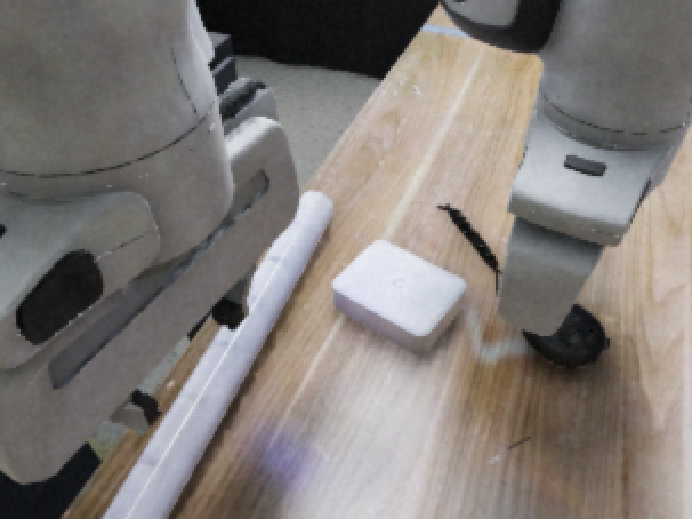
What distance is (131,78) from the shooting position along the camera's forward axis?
173 mm

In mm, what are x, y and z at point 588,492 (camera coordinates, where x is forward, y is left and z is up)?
(396, -167, -162)

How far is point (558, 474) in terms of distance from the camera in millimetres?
406

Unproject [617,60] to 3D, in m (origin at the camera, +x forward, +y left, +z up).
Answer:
(0.291, -0.135, 0.098)

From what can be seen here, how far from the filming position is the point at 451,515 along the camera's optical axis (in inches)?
15.22

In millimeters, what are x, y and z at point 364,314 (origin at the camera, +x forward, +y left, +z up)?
(491, -15, -48)

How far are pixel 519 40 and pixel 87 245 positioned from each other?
10.04 inches

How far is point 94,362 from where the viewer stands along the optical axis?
9.09 inches

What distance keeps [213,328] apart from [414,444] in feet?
0.66

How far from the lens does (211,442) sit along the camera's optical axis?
42.7cm

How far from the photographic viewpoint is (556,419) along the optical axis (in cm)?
43.6

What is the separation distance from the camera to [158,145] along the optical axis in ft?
0.61

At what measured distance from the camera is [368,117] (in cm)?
74.3

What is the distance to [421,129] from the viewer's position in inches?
28.42
